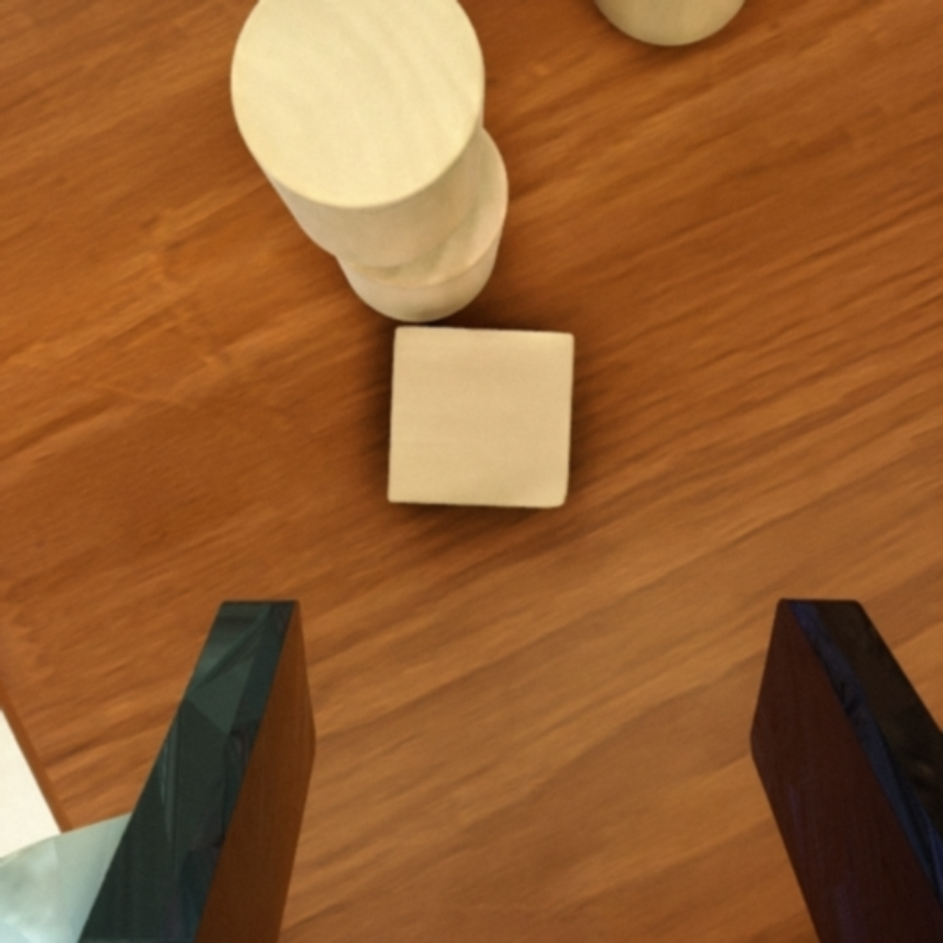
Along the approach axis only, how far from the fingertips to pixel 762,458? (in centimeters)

6.9 centimeters.

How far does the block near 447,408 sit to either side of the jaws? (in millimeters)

Left 11 millimeters.

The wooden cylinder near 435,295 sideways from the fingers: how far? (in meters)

Left 0.012 meters.

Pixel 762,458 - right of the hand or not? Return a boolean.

True

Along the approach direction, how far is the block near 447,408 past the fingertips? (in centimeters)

5.9 centimeters.

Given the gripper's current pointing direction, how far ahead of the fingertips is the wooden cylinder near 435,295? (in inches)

2.4 inches.

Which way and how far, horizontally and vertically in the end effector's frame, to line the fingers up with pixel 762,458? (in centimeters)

Right 4.7 centimeters and down 1.3 centimeters.

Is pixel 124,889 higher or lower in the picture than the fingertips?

Lower.

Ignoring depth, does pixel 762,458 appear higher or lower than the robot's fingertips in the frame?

Higher.

